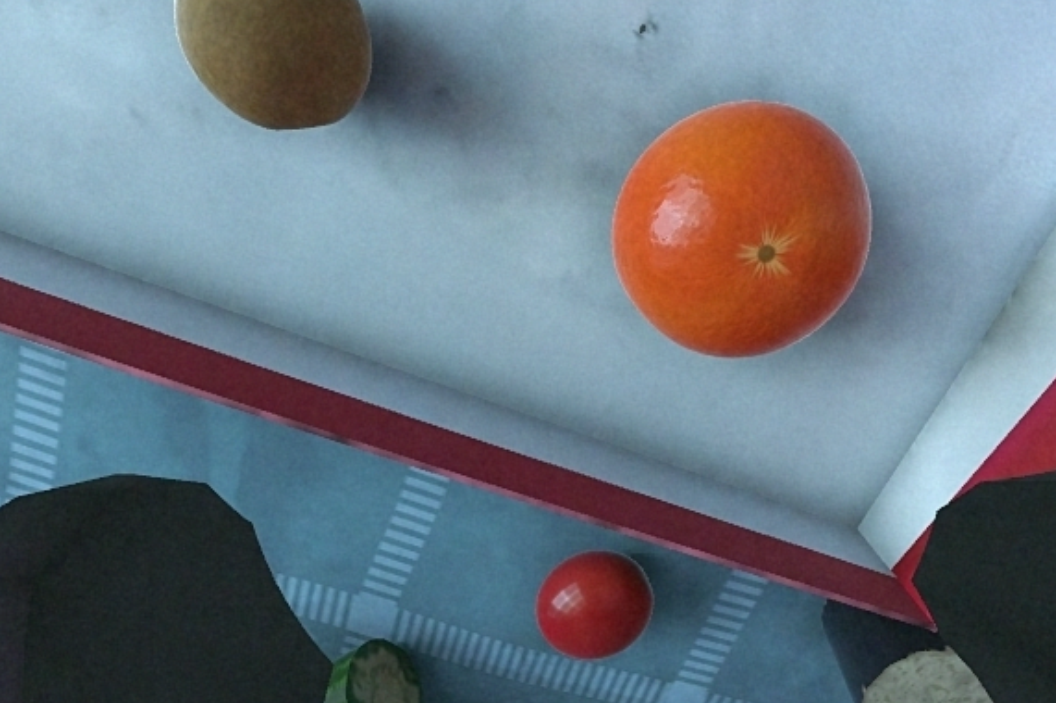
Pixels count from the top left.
further back: the orange tangerine at (755,234) or the red cherry tomato at (577,598): the red cherry tomato
the red cherry tomato at (577,598) aperture needed: 2.7 centimetres
the orange tangerine at (755,234) breadth: 4.1 centimetres
